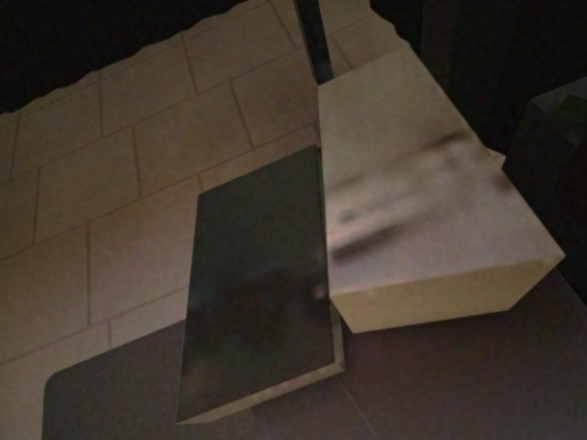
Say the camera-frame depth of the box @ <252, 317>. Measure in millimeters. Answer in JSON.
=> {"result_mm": 192}
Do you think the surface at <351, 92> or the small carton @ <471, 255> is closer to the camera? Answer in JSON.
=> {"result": "small carton @ <471, 255>"}
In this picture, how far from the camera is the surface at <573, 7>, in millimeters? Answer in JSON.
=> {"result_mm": 309}
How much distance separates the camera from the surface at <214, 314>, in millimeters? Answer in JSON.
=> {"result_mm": 198}
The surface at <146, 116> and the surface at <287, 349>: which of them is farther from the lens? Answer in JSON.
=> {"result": "surface at <146, 116>"}
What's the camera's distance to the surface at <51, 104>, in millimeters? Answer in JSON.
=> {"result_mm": 1353}
